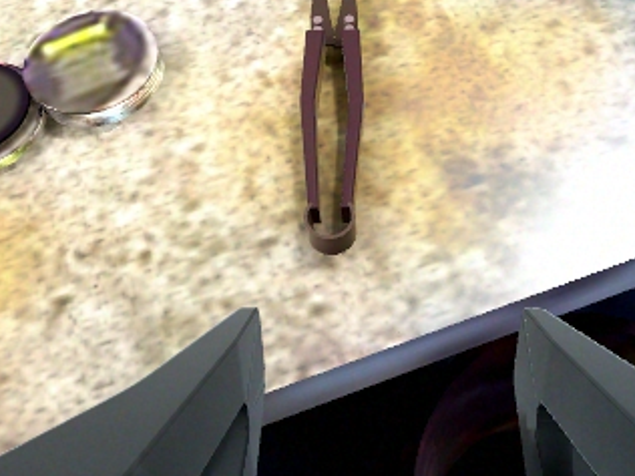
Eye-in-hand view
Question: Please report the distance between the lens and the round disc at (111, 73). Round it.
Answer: Around 0.22 metres.

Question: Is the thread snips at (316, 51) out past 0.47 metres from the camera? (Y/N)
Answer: N.

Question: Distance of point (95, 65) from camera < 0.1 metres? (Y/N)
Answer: N.

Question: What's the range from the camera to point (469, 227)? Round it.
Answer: The camera is 0.20 metres from point (469, 227).

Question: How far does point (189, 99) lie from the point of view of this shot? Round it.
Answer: 0.23 metres.

